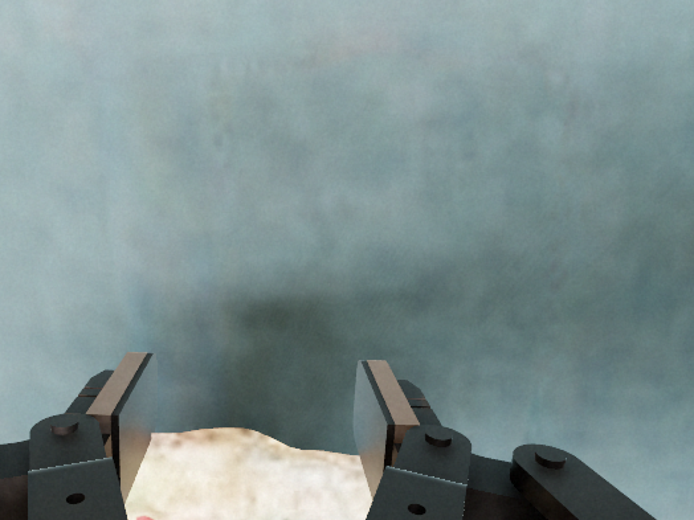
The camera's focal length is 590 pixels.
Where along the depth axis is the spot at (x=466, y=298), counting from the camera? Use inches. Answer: 7.9 inches.
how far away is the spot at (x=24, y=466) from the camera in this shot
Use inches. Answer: 3.8 inches.
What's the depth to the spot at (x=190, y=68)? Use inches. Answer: 6.8 inches.
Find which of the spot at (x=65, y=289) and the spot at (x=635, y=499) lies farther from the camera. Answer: The spot at (x=635, y=499).
